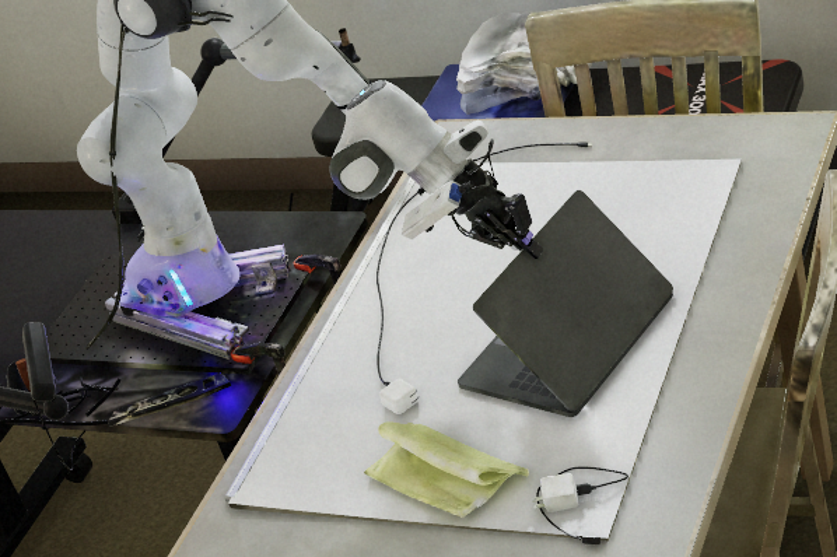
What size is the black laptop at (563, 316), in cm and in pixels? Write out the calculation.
Actual span: about 33.0 cm
Edges: (491, 396), (631, 242)
Apparent span = sqrt((631 - 491)^2 + (396 - 242)^2) = 208 px
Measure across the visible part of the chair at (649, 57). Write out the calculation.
Actual span: about 42.4 cm
Edges: (532, 60), (761, 55)
Apparent span = sqrt((761 - 532)^2 + (60 - 55)^2) = 229 px
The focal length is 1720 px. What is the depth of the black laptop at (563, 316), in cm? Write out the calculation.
Depth = focal length * actual span / apparent span = 1720 * 33.0 / 208 = 272.9 cm
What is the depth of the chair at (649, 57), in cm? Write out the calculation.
Depth = focal length * actual span / apparent span = 1720 * 42.4 / 229 = 318.5 cm
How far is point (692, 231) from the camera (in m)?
2.793
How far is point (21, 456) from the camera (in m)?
4.136
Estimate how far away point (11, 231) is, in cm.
350.5
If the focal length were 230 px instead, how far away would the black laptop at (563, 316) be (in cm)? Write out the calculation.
Depth = focal length * actual span / apparent span = 230 * 33.0 / 208 = 36.5 cm
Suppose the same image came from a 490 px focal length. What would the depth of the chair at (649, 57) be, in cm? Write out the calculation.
Depth = focal length * actual span / apparent span = 490 * 42.4 / 229 = 90.7 cm
